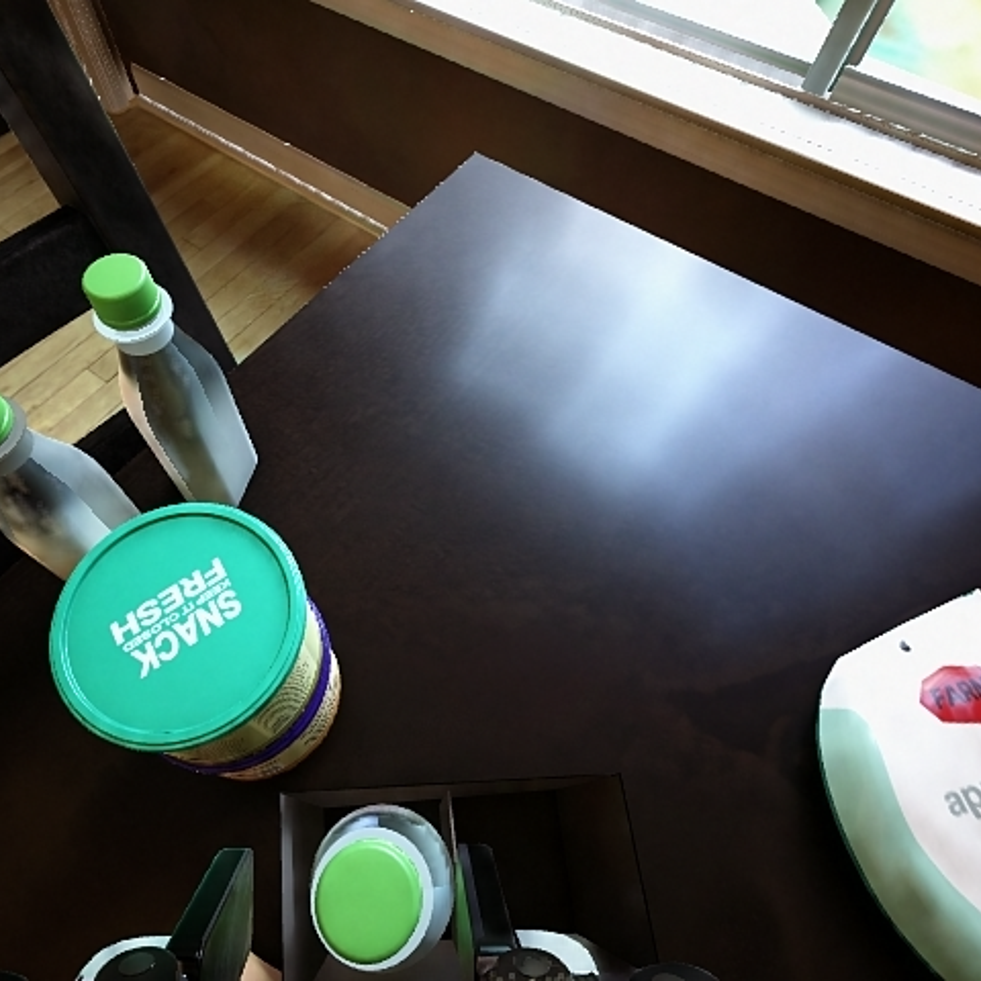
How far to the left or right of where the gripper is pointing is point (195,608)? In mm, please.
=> 62 millimetres left
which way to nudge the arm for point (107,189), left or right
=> Left
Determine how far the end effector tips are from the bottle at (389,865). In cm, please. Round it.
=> About 2 centimetres
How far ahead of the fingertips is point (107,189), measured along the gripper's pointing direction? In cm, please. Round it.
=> About 20 centimetres
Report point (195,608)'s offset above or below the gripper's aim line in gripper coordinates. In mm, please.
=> 50 millimetres up
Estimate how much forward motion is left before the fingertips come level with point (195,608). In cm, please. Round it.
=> About 9 centimetres
